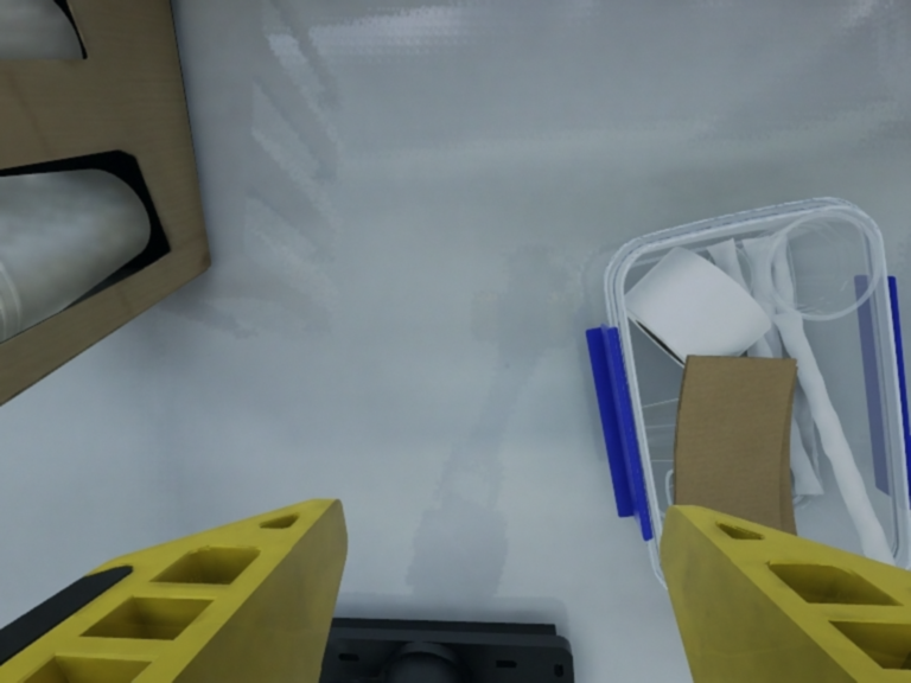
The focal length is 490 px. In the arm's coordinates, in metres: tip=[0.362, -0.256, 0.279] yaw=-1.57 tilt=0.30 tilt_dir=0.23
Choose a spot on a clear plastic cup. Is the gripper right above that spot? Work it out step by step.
Clear plastic cup: at (822, 254)
Where the gripper would land: (516, 341)
Error right in the picture ~ 0.153 m
Error up in the picture ~ 0.053 m
Picture right, in the arm's axes = (cos(yaw), sin(yaw)) = (cos(-1.57), sin(-1.57)) = (0.001, -1.000)
Picture up, in the arm's axes = (-sin(yaw), cos(yaw)) = (1.000, 0.001)
Move = error right * picture right + error up * picture up = 0.153 * (0.001, -1.000) + 0.053 * (1.000, 0.001) = (0.053, -0.153) m
Target = tip + move = (0.362, -0.256) + (0.053, -0.153) = (0.415, -0.409) m
Distance to move = sqrt(0.053**2 + (-0.153)**2) = 0.162 m
Lined up (within 0.02 m)? 0.162 >= 0.02, so no
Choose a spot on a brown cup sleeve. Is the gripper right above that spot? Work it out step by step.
Brown cup sleeve: at (785, 499)
Where the gripper would land: (516, 341)
Error right in the picture ~ 0.147 m
Error up in the picture ~ -0.079 m
Picture right, in the arm's axes = (cos(yaw), sin(yaw)) = (cos(-1.57), sin(-1.57)) = (0.001, -1.000)
Picture up, in the arm's axes = (-sin(yaw), cos(yaw)) = (1.000, 0.001)
Move = error right * picture right + error up * picture up = 0.147 * (0.001, -1.000) + (-0.079) * (1.000, 0.001) = (-0.079, -0.147) m
Target = tip + move = (0.362, -0.256) + (-0.079, -0.147) = (0.283, -0.403) m
Distance to move = sqrt((-0.079)**2 + (-0.147)**2) = 0.167 m
Lined up (within 0.02 m)? 0.167 >= 0.02, so no
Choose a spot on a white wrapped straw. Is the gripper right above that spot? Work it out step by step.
White wrapped straw: at (828, 435)
Where the gripper would land: (516, 341)
Error right in the picture ~ 0.163 m
Error up in the picture ~ -0.041 m
Picture right, in the arm's axes = (cos(yaw), sin(yaw)) = (cos(-1.57), sin(-1.57)) = (0.001, -1.000)
Picture up, in the arm's axes = (-sin(yaw), cos(yaw)) = (1.000, 0.001)
Move = error right * picture right + error up * picture up = 0.163 * (0.001, -1.000) + (-0.041) * (1.000, 0.001) = (-0.041, -0.163) m
Target = tip + move = (0.362, -0.256) + (-0.041, -0.163) = (0.321, -0.419) m
Distance to move = sqrt((-0.041)**2 + (-0.163)**2) = 0.168 m
Lined up (within 0.02 m)? 0.168 >= 0.02, so no
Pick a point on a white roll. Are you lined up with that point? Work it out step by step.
White roll: at (676, 304)
Where the gripper would land: (516, 341)
Error right in the picture ~ 0.079 m
Error up in the picture ~ 0.029 m
Picture right, in the arm's axes = (cos(yaw), sin(yaw)) = (cos(-1.57), sin(-1.57)) = (0.001, -1.000)
Picture up, in the arm's axes = (-sin(yaw), cos(yaw)) = (1.000, 0.001)
Move = error right * picture right + error up * picture up = 0.079 * (0.001, -1.000) + 0.029 * (1.000, 0.001) = (0.029, -0.079) m
Target = tip + move = (0.362, -0.256) + (0.029, -0.079) = (0.391, -0.335) m
Distance to move = sqrt(0.029**2 + (-0.079)**2) = 0.084 m
Lined up (within 0.02 m)? 0.084 >= 0.02, so no
